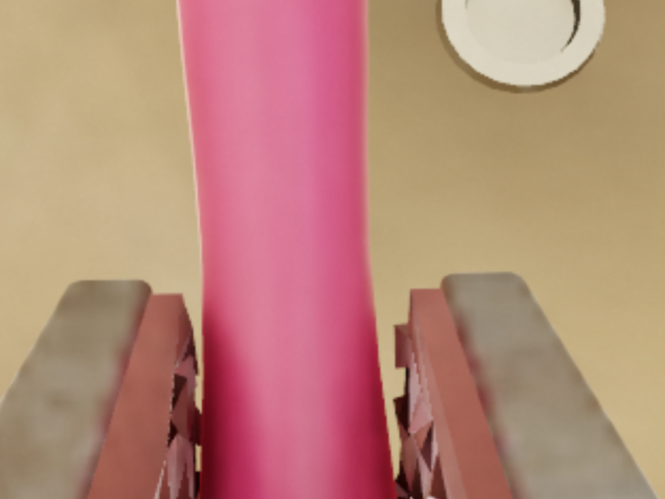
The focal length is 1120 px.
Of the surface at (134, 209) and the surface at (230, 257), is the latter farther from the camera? nope
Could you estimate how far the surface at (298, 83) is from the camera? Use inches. 2.8 inches
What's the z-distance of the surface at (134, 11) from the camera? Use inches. 12.9 inches
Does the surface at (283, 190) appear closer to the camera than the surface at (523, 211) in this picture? yep
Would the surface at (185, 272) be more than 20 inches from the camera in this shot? nope
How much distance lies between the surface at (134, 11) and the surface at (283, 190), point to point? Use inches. 10.7 inches
